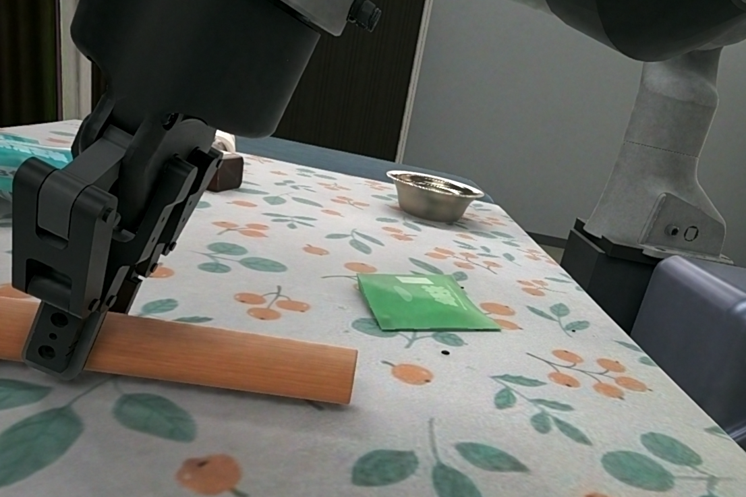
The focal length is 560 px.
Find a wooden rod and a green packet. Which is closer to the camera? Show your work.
Wooden rod: pixel (234, 350), depth ≈ 24.7 cm
Green packet: pixel (406, 304), depth ≈ 40.1 cm
Compare the depths: 24.7 < 40.1
Closer: wooden rod
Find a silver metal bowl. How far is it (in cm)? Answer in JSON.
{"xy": [442, 208], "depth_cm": 72.1}
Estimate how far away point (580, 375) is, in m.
0.372
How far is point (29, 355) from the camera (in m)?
0.224
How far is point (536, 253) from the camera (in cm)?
69.3
